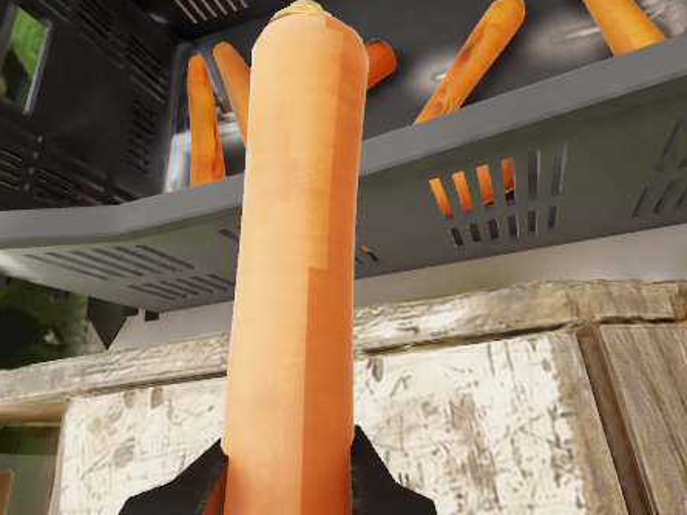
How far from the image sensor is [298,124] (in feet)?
0.399

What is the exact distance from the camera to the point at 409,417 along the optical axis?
231mm

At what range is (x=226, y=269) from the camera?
400 millimetres

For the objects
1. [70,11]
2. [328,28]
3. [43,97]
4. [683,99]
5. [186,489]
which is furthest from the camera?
[70,11]

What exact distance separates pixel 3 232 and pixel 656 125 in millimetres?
348

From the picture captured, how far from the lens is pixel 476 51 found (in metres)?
0.425

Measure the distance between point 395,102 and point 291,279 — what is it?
1.340 feet

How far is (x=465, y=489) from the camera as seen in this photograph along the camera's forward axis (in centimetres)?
21.8

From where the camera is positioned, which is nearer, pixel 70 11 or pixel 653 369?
pixel 653 369

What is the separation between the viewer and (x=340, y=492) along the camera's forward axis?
0.342ft

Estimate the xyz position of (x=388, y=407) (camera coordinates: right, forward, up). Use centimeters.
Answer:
(1.9, 23.5, -6.0)

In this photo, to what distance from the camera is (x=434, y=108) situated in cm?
43.1

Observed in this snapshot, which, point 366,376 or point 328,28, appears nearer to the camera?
point 328,28

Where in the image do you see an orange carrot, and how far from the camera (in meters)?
(453, 96), 0.430 meters

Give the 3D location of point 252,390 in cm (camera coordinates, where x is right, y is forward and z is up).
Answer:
(-1.8, 10.7, -2.4)

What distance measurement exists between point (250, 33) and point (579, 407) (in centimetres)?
53.3

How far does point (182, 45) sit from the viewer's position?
0.608 metres

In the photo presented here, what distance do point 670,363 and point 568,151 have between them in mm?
106
